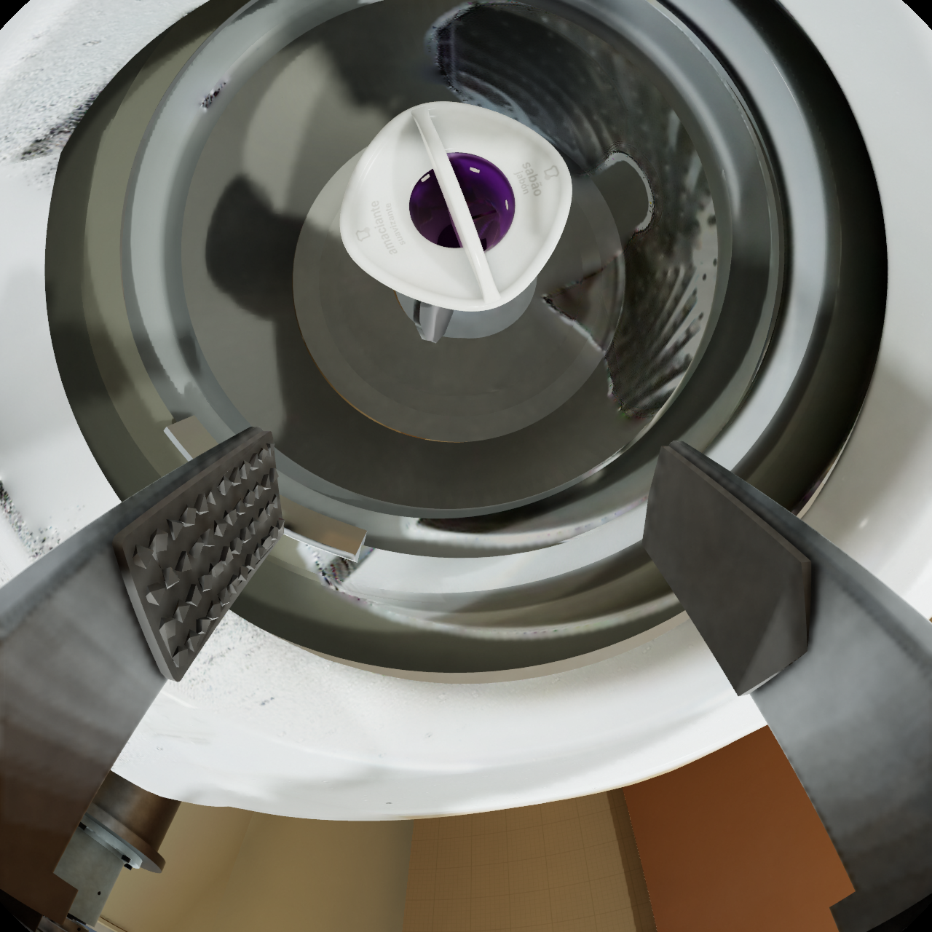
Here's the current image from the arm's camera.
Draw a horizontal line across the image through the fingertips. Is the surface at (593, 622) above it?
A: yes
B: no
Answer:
B
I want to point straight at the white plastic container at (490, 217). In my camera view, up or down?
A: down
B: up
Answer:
B
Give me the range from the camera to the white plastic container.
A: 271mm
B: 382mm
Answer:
A
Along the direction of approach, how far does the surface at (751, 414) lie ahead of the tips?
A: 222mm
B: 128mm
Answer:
B
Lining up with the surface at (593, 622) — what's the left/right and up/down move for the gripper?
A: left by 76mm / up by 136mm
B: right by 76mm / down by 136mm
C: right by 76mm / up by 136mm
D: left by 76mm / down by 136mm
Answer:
B
